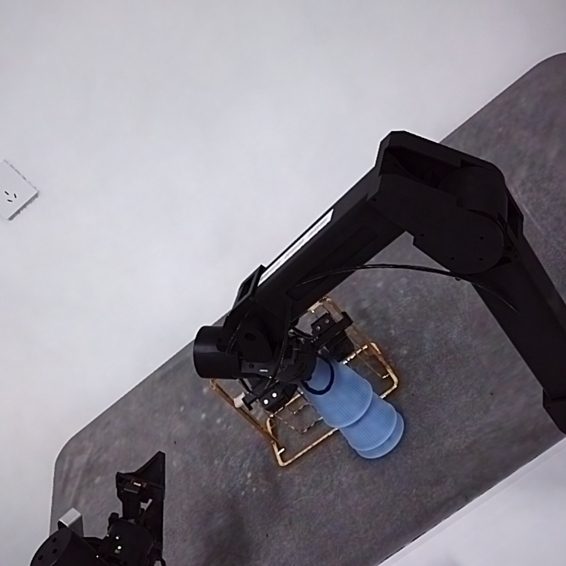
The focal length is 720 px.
### Judging from the image, how far is the gold cup rack located at (x=228, y=398) from the spot at (x=49, y=300)?
0.56 meters

### Need depth of the gold cup rack located at (x=228, y=398) from the camera.
1.12 meters

### how far away is the blue cup located at (x=367, y=426) from the camera in this shot
0.99 meters

### Work out how far the spot at (x=93, y=188) is from the camera's viewpoint.
1.40 meters

### Based on this photo, what's the distance between the spot at (x=93, y=188) and the blue cup located at (x=367, y=426)?
0.74 meters

### What's the distance from my viewpoint to the spot at (x=518, y=202)?
1.22 meters

### Okay, the spot at (x=366, y=559) versus the spot at (x=161, y=18): which one's closer to the camera?
the spot at (x=366, y=559)

### How far does the spot at (x=41, y=45) lie from the point of view of this shot?
1.27 meters

